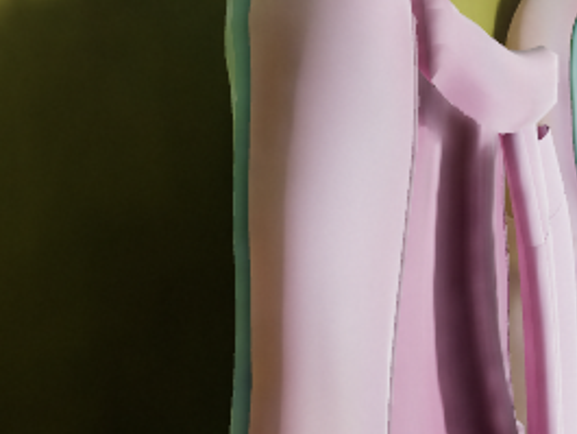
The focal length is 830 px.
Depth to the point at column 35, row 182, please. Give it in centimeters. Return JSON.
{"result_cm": 14.8}
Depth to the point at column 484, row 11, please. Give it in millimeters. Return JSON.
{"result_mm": 371}
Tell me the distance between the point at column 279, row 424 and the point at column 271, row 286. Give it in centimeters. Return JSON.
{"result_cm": 1.3}
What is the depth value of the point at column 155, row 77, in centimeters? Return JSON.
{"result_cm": 17.7}
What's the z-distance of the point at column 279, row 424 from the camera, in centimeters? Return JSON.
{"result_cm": 7.4}
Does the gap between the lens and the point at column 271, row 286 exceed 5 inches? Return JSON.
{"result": false}
